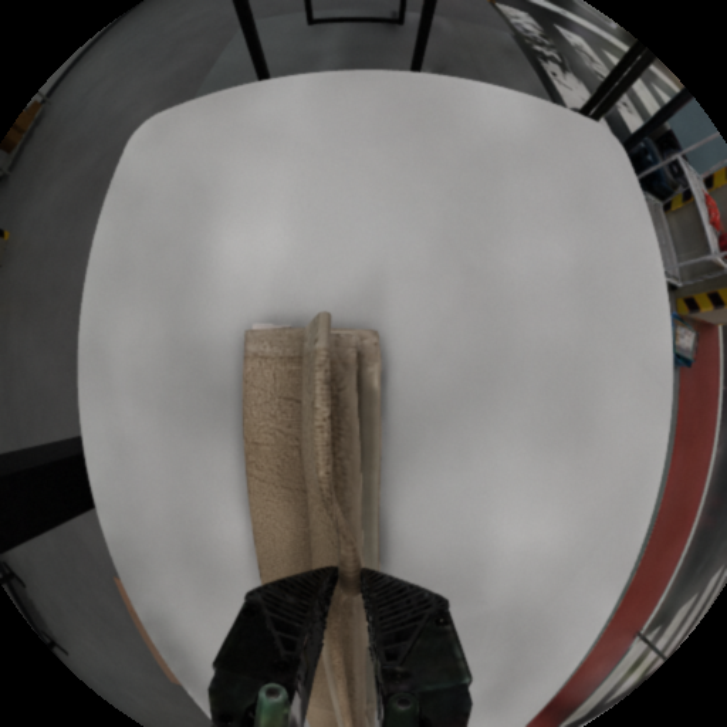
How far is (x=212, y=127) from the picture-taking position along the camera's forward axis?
18.5 cm

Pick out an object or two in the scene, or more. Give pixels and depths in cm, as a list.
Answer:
- rack [669, 261]: 90.8 cm

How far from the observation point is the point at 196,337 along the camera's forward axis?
182 millimetres

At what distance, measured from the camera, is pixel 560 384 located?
0.18 m

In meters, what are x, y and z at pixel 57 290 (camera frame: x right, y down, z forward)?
(-1.724, -0.412, 0.959)

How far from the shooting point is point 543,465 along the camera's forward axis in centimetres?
17.7

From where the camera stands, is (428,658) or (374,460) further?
(374,460)

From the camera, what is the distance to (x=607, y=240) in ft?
0.58

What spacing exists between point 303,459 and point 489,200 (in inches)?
8.56

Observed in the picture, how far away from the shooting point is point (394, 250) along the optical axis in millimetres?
181

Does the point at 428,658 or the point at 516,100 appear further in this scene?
the point at 516,100

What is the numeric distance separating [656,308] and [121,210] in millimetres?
523

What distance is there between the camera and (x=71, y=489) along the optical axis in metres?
0.38

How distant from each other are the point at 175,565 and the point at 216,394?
17.5 cm

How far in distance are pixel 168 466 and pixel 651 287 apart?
45.3 cm

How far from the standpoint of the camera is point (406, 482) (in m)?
0.18

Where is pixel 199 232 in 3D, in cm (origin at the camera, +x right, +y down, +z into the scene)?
(-12.5, -10.0, 18.3)
